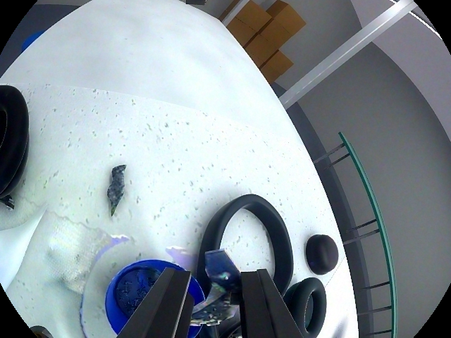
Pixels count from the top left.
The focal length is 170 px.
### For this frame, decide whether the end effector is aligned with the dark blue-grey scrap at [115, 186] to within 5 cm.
no

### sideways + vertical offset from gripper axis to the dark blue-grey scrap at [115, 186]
You'd move 3.7 in to the left and 1.5 in up.

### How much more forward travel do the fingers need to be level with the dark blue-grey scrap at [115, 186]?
Still 2.7 in.

